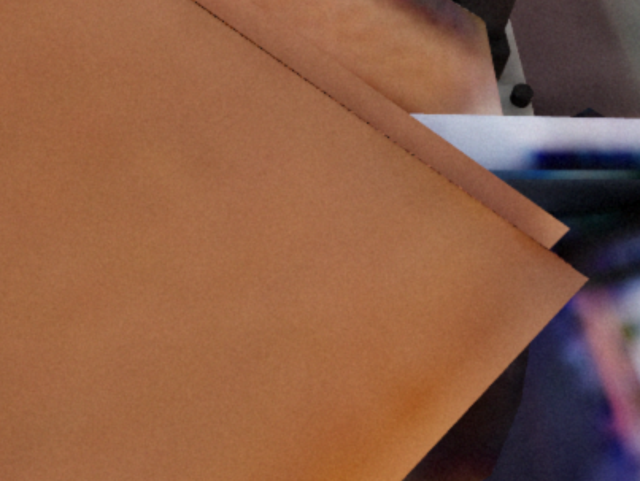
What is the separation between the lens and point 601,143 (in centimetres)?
8.9

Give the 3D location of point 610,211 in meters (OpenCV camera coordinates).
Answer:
(0.061, -0.006, 0.096)

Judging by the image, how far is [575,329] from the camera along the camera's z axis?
0.086 meters

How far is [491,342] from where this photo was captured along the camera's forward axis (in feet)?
0.146

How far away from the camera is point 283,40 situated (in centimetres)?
6.9

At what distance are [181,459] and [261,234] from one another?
0.018 meters

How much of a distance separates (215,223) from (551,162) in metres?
0.069

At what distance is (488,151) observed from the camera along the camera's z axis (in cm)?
8.9

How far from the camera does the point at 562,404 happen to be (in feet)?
0.266

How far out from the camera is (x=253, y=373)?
0.147 ft

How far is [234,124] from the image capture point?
0.046 meters

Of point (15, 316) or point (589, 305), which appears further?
point (589, 305)

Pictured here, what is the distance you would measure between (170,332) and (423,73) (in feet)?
0.260

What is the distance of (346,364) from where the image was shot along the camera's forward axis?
0.146 ft

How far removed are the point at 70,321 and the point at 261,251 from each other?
0.015 metres

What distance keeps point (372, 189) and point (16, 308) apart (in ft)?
0.095

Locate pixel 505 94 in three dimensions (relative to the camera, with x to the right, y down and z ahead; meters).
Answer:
(0.350, -0.276, 0.872)

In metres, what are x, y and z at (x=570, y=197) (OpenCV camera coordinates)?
(0.051, -0.008, 0.094)

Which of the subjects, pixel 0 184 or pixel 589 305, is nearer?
pixel 0 184

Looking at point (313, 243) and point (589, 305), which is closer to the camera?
point (313, 243)

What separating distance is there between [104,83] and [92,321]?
20mm
